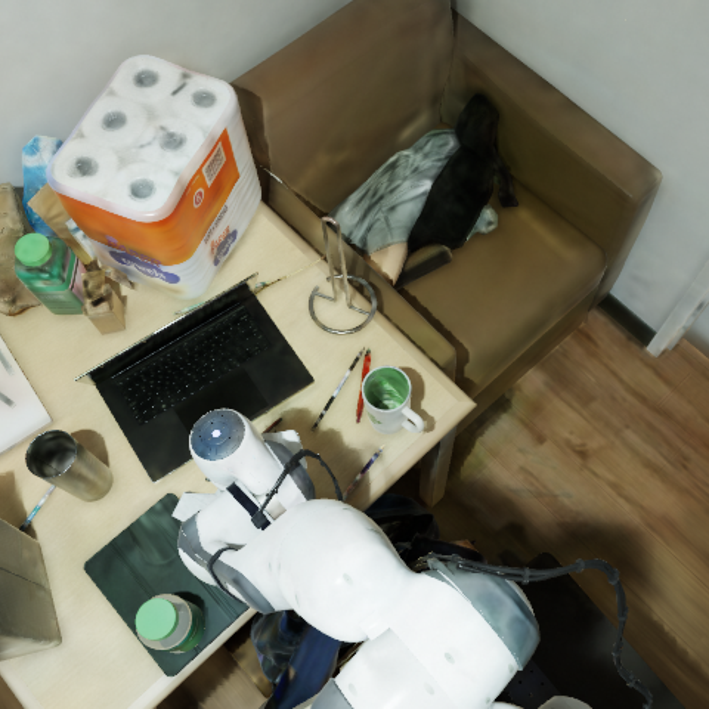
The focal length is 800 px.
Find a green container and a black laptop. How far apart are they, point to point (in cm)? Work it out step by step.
Green container: pixel (59, 282), depth: about 144.8 cm
Black laptop: pixel (245, 368), depth: about 151.6 cm
Difference across the image: about 36.0 cm
Depth difference = 151.6 - 144.8 = 6.8 cm
Total distance = sqrt(difference across the image^2 + depth difference^2) = sqrt(36.0^2 + 6.8^2) = 36.6 cm
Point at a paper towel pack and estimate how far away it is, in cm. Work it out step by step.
Position in the image: (148, 129)
Edge pixels: (79, 121), (248, 225)
Span in the image = sqrt((248 - 79)^2 + (225 - 121)^2) = 198 px
Real span: about 36.9 cm
Depth = focal length * real span / span in the image = 800 * 36.9 / 198 = 149.1 cm
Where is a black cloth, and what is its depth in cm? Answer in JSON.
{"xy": [464, 197], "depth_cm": 196.2}
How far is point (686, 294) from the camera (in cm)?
206.6
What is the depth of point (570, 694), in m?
1.303
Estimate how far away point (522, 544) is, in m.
2.168
